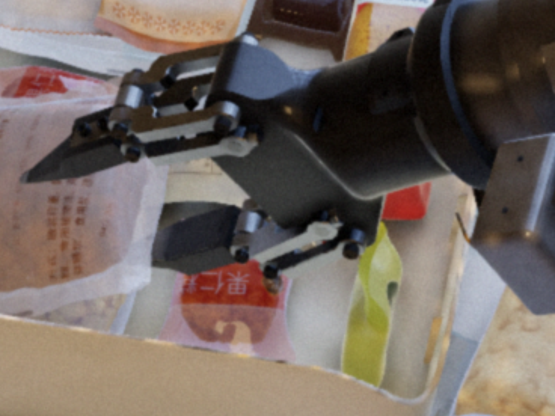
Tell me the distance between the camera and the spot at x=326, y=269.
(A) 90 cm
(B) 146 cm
A
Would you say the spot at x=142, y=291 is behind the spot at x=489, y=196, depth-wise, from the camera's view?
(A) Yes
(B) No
A
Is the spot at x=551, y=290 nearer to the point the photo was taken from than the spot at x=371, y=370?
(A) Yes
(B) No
A
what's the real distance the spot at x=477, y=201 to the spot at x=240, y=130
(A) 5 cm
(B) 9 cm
B
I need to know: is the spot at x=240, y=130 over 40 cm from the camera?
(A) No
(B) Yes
B
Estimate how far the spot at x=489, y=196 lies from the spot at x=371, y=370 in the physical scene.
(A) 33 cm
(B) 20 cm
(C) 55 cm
B
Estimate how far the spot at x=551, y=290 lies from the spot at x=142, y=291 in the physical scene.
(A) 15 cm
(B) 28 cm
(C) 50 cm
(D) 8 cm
B
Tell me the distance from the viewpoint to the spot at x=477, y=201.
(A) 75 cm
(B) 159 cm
A
